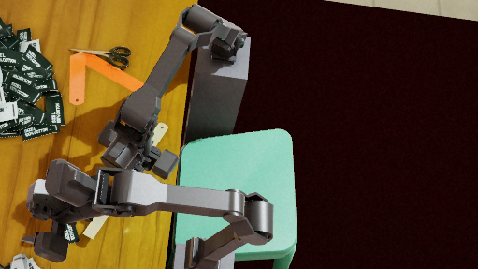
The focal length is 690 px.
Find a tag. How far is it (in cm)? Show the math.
Location: (17, 84)
Edge pixels: (8, 83), (39, 98)
Apparent span = sqrt((39 - 8)**2 + (98 - 83)**2) = 34 px
True span ~ 8.4 cm
Depth = focal length * true span / apparent span = 690 * 8.4 / 34 = 170.5 cm
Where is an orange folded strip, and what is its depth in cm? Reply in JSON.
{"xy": [84, 59], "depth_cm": 180.3}
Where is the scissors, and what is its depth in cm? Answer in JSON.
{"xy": [112, 52], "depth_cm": 181.8}
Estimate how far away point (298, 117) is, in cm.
269.5
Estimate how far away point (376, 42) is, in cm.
291.1
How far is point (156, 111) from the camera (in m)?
1.44
